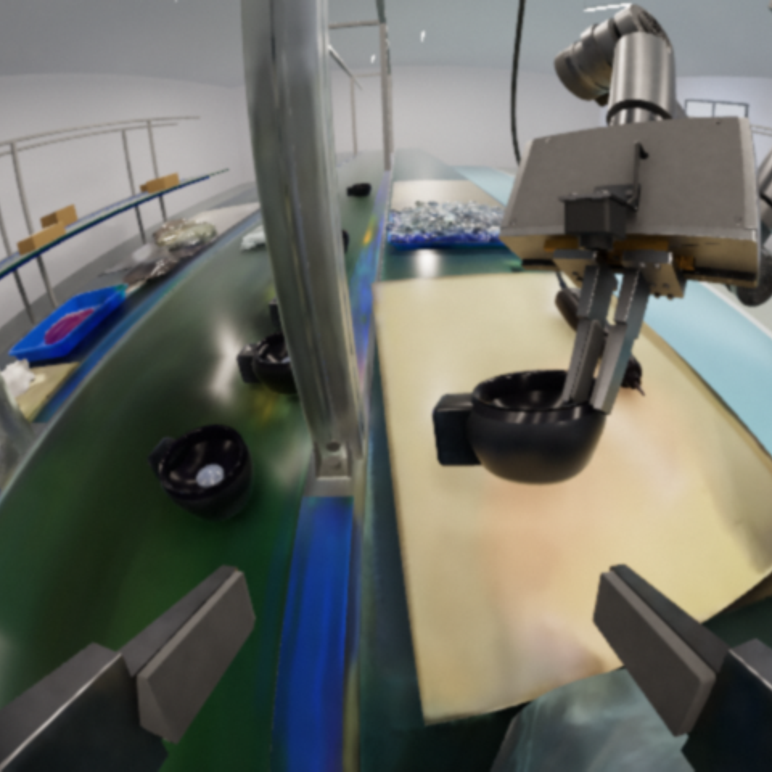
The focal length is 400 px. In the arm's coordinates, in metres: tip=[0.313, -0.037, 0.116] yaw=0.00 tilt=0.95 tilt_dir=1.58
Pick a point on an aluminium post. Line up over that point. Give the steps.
Aluminium post: at (272, 42)
Where the gripper would land: (426, 696)
Gap right in the image ≈ -0.075 m
Gap up in the image ≈ 0.189 m
Image right, in the arm's axes = (cos(yaw), sin(yaw)) = (cos(0.00), sin(0.00)) = (1.000, 0.000)
Image up, in the arm's axes = (-sin(yaw), cos(yaw)) = (0.000, 1.000)
Move = gap right × image right + gap up × image up = -0.075 × (1.000, 0.000) + 0.189 × (0.000, 1.000) = (-0.075, 0.189) m
Target = tip + move = (0.313, -0.037) + (-0.075, 0.189) = (0.238, 0.152) m
Distance to move = √((-0.075)² + 0.189²) = 0.203 m
Lined up to begin with (within 0.02 m)? 0.203 ≥ 0.02, so no
